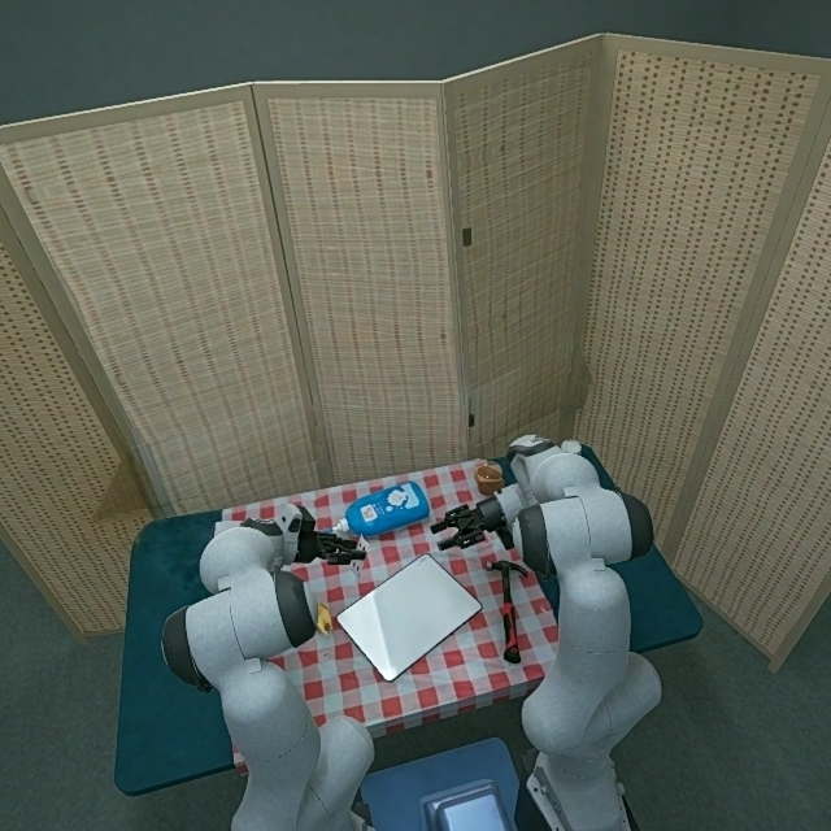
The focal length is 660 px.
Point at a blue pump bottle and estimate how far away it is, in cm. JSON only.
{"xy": [403, 503], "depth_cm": 185.1}
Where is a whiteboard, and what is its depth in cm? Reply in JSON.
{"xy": [390, 634], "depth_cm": 161.9}
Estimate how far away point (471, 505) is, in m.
1.914
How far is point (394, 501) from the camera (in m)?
1.855
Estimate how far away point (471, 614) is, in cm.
164.8
